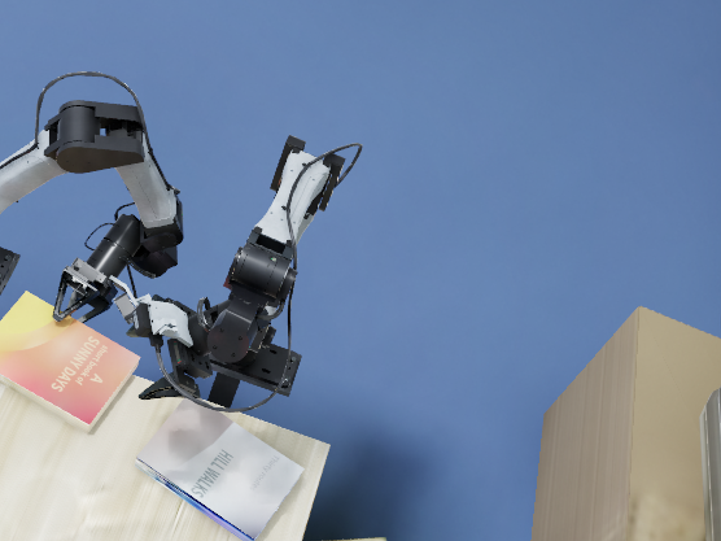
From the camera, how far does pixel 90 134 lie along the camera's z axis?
6.191 ft

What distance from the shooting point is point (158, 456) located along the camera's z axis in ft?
6.518

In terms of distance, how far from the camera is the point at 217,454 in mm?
2015

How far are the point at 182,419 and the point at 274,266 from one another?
0.424 meters

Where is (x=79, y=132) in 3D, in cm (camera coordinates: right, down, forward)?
(-41.1, -20.1, 187.9)

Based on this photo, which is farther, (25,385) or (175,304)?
(25,385)

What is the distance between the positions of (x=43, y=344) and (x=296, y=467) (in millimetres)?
448

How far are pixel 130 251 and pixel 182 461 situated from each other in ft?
1.192

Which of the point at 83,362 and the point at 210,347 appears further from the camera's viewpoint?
the point at 83,362

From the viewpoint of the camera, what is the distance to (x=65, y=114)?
1903mm

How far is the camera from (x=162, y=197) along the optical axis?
2.021 metres

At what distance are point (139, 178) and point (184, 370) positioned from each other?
359 millimetres

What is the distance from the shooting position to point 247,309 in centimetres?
169.5

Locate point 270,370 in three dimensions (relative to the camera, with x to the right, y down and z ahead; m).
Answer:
(-0.150, 0.166, 2.139)

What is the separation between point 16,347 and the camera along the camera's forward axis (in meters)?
2.030

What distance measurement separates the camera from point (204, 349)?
69.88 inches

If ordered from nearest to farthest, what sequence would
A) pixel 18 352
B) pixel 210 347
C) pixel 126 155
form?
pixel 210 347
pixel 126 155
pixel 18 352

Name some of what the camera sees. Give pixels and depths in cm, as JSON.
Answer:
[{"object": "grey book", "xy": [188, 456], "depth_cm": 200.1}]
